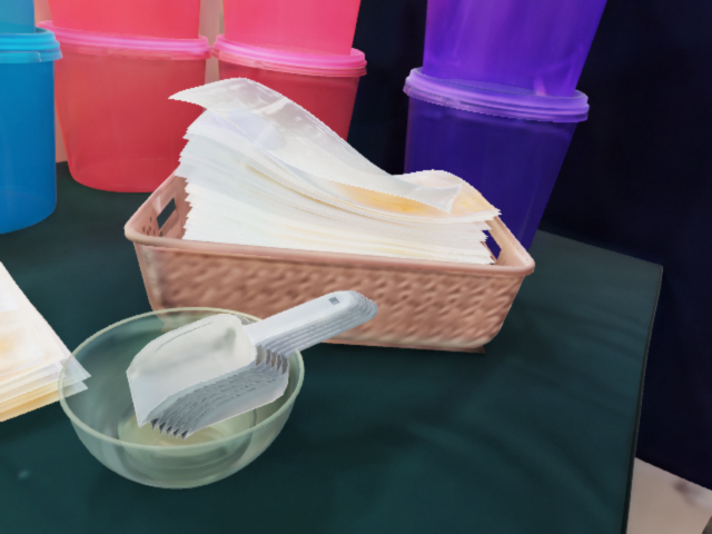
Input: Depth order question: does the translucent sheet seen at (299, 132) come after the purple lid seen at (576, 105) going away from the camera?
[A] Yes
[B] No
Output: [B] No
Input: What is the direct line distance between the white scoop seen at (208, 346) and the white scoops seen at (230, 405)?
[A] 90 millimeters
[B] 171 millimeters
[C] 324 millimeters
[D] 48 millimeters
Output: [D] 48 millimeters
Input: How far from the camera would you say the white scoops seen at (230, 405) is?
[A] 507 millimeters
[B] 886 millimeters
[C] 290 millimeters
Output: [C] 290 millimeters
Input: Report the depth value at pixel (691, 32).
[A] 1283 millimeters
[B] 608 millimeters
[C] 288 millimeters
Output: [B] 608 millimeters
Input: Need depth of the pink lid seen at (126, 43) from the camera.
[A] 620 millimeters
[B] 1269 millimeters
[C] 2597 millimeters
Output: [A] 620 millimeters
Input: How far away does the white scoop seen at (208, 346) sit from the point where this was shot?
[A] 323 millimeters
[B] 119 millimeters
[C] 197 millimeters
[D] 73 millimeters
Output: [A] 323 millimeters
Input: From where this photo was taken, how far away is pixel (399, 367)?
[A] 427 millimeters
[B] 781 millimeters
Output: [A] 427 millimeters
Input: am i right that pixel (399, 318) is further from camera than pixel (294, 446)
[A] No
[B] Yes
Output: [B] Yes
